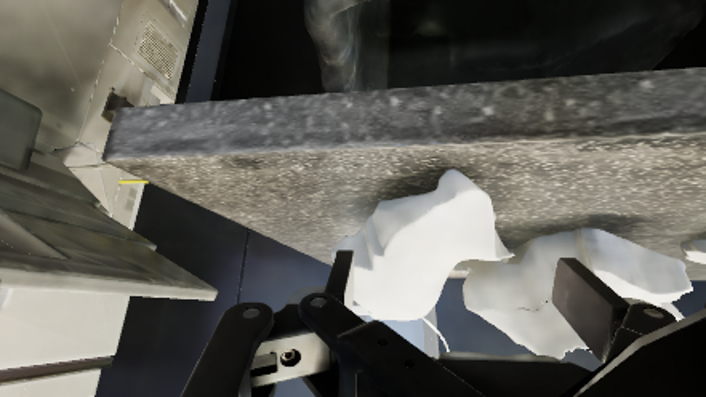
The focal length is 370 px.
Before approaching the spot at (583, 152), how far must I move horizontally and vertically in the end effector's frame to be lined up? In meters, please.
Go 0.068 meters right and 0.047 meters up.
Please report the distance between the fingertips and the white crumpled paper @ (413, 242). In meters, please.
roughly 0.037 meters
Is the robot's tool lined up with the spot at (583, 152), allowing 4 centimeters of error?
no
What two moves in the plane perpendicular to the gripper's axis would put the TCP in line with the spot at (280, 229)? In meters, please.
You'd move 0.133 meters left and 0.057 meters down.
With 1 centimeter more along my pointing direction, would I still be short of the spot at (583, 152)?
yes
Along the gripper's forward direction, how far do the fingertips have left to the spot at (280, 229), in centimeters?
18.7 centimeters more.
